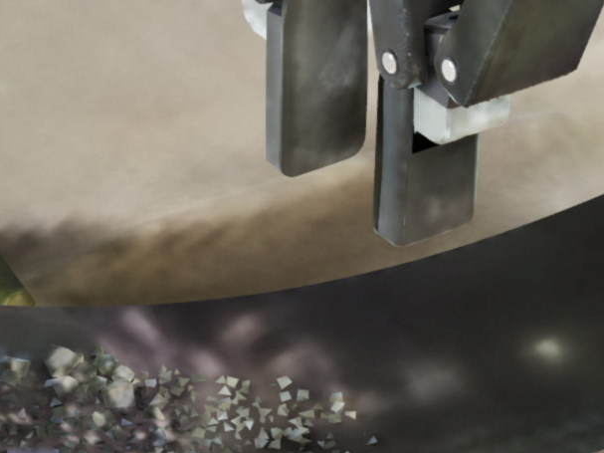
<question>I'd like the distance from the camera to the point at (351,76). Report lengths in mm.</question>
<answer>833 mm</answer>
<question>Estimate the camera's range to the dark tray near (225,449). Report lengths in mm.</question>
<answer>1081 mm</answer>
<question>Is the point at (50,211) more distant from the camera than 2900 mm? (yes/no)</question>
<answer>no</answer>
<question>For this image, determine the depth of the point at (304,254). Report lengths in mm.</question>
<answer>1167 mm</answer>
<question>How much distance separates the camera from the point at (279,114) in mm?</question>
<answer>827 mm</answer>
